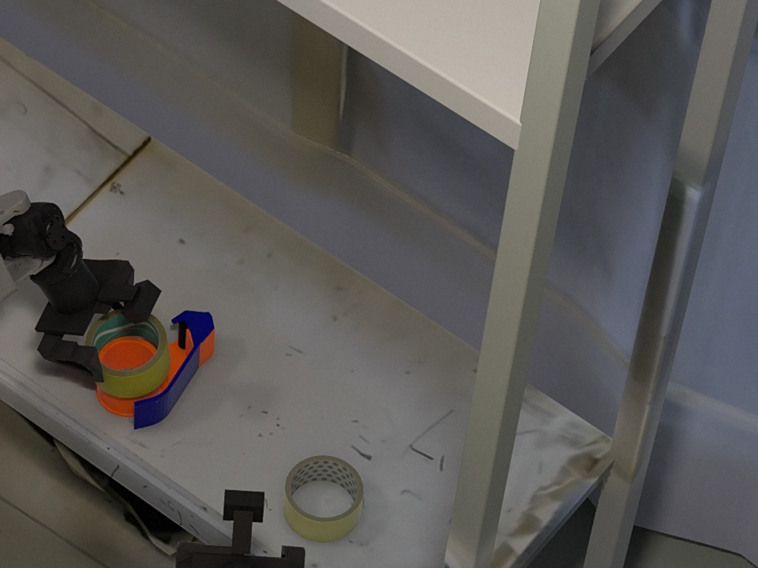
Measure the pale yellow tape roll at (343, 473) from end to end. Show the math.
Actual size ≈ 9.9 cm
Edges: (318, 542), (327, 456)
Size in the image = √((327 - 318)² + (542 - 456)²) = 86 px
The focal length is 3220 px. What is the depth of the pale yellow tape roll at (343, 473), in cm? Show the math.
Distance from the camera = focal length · actual size / size in the image = 3220 · 9.9 / 86 = 370.7 cm
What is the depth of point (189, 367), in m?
3.733
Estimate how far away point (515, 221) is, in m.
2.851
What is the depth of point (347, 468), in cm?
365.2
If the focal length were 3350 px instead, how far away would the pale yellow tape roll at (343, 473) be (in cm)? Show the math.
Distance from the camera = focal length · actual size / size in the image = 3350 · 9.9 / 86 = 385.6 cm
